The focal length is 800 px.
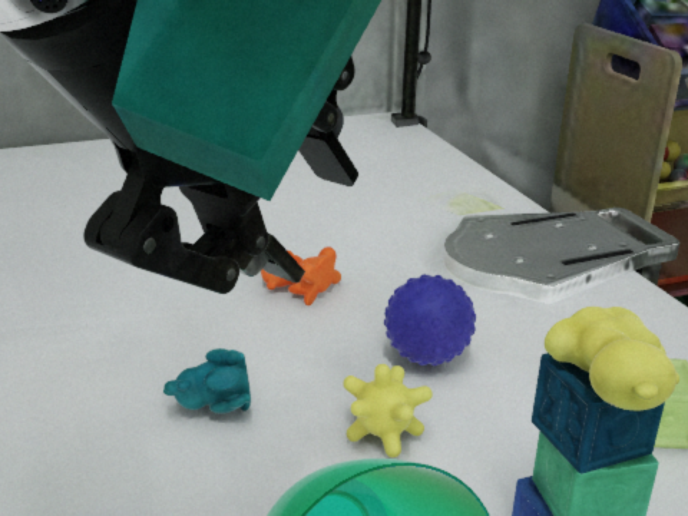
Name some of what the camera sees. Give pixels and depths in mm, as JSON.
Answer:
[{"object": "grey metal plate", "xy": [531, 248], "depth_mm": 935}, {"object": "purple ball", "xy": [449, 317], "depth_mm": 711}, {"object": "yellow spiky toy", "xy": [374, 407], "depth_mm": 631}]

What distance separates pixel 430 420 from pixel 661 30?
1016 mm

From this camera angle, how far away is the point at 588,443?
464mm

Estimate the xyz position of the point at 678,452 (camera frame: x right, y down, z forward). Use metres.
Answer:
(0.274, 0.159, 0.653)

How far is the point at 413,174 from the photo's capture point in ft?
3.965

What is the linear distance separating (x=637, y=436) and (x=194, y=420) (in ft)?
1.204

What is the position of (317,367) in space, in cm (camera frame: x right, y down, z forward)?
(-2.5, 10.4, 75.4)

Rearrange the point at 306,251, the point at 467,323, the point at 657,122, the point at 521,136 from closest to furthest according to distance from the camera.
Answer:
1. the point at 467,323
2. the point at 306,251
3. the point at 657,122
4. the point at 521,136

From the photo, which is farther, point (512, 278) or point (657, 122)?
point (657, 122)

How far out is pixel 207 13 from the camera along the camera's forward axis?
0.583 ft

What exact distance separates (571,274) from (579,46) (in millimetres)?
790

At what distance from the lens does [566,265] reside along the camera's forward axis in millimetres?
897

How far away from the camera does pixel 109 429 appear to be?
0.670 m

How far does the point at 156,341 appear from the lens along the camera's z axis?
31.12 inches

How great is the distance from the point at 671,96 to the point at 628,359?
1019mm

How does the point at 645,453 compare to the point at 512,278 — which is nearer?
the point at 645,453

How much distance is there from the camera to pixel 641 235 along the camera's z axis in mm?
995

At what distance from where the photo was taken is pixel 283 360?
0.764m
